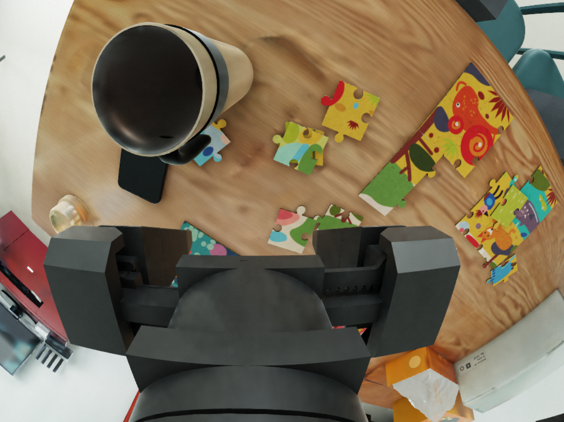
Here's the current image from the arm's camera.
the animal jigsaw puzzle near 450,120 left-right relation to gripper: Right.
horizontal and vertical TCP correction for the spot at pixel 160,11: Left by 4.6 inches and up by 9.5 inches.
the animal jigsaw puzzle near 450,120 depth along approach from the jaw tips: 3.8 inches.
